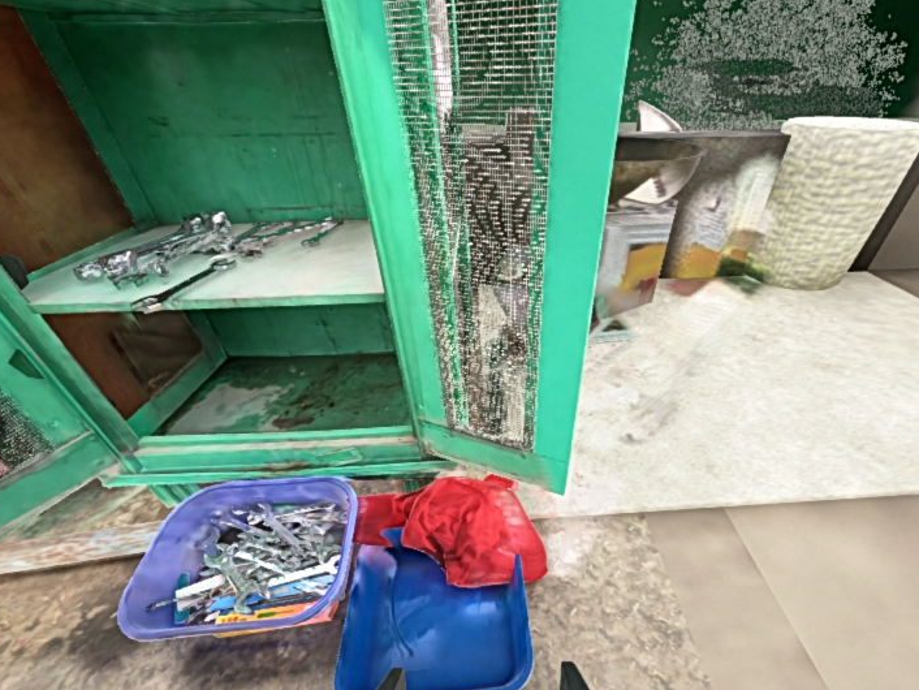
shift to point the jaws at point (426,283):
Left: 8.5cm and up: 9.4cm
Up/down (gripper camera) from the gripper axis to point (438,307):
Up
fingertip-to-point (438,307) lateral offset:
Left: 7.4cm
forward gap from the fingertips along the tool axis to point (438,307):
41.5cm
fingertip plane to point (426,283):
40.6cm
